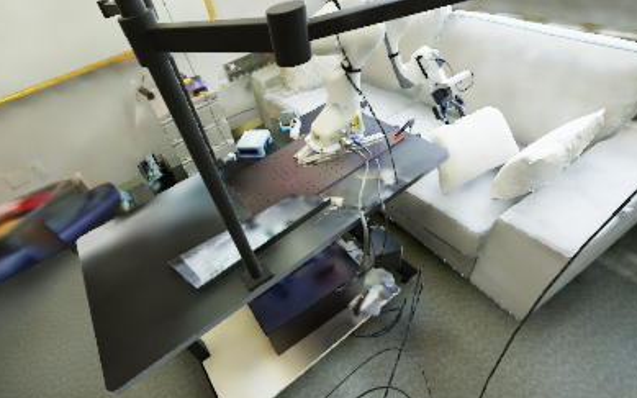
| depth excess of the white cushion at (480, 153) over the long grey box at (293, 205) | 0.43 m |
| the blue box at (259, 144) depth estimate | 1.20 m |
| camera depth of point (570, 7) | 1.77 m |
